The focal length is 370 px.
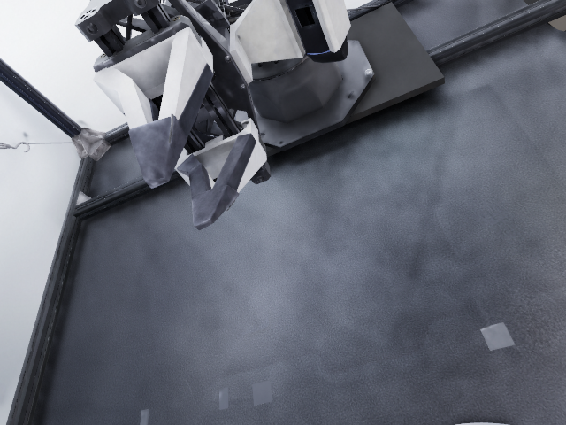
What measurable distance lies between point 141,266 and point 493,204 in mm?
439

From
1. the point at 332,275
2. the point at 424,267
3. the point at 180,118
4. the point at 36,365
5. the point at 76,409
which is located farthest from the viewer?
the point at 36,365

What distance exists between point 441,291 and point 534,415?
109 millimetres

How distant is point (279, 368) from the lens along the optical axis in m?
0.36

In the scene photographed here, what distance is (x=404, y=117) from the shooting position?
46.4 cm

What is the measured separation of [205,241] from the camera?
489 mm

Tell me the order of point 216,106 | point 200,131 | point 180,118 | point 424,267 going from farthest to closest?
1. point 424,267
2. point 200,131
3. point 216,106
4. point 180,118

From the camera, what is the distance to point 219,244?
0.47 m

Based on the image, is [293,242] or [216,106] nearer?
[216,106]

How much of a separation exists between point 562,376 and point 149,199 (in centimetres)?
54.1

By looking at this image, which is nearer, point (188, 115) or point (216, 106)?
point (188, 115)

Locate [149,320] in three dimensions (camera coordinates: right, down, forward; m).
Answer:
(-0.165, 0.135, 0.456)

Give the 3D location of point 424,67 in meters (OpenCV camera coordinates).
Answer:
(0.177, -0.182, 0.463)

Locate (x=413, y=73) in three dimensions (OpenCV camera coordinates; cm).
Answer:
(16.5, -17.6, 46.5)

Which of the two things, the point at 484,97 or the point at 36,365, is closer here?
the point at 484,97

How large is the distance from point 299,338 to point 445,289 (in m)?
0.15

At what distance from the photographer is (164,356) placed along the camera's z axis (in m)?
0.42

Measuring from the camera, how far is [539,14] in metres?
0.44

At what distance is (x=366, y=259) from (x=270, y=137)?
0.708 feet

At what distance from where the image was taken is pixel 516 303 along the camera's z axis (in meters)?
0.31

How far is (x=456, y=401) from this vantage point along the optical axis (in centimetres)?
29.1

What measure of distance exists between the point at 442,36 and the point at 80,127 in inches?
25.25

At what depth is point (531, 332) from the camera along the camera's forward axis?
0.969 ft
